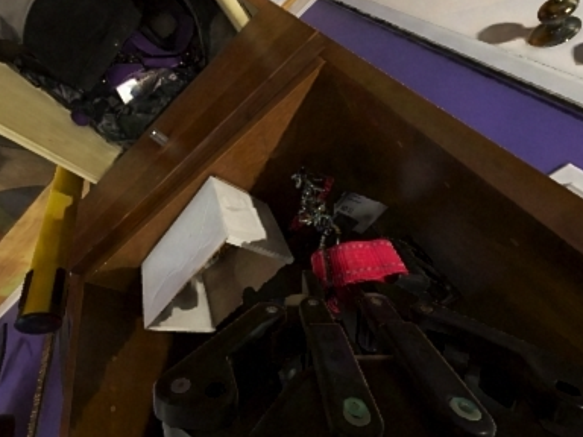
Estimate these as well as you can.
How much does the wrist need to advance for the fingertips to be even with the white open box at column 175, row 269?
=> Along the gripper's pointing direction, the white open box at column 175, row 269 lies ahead of the fingertips by 9.5 centimetres.
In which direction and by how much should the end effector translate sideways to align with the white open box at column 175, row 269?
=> I need to move sideways to line up with the white open box at column 175, row 269, and the move is 12.1 centimetres to the left.
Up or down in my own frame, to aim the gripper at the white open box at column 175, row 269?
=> In the end effector's frame, pointing straight at the white open box at column 175, row 269 requires the gripper to move down.
